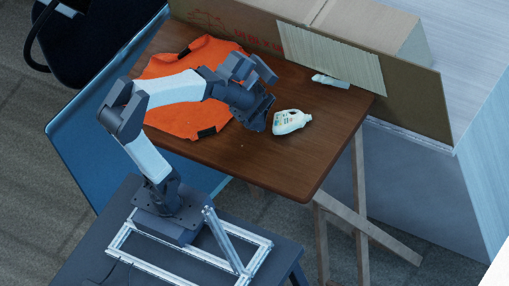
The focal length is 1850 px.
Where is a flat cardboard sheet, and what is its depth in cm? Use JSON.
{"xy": [425, 110], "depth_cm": 441.0}
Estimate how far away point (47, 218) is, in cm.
549.6
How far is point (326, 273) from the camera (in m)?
4.95
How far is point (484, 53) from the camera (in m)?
4.60
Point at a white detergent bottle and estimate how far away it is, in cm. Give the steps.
Position in the image: (283, 118)
Edges: (272, 125), (311, 115)
Apparent size = sqrt((311 - 272)^2 + (125 - 115)^2) = 40 px
Physical size ≈ 9.7 cm
Depth = focal length * physical size / apparent size = 1850 * 9.7 / 40 = 448.6 cm
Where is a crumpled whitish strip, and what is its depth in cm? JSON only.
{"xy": [342, 85], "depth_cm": 451.6}
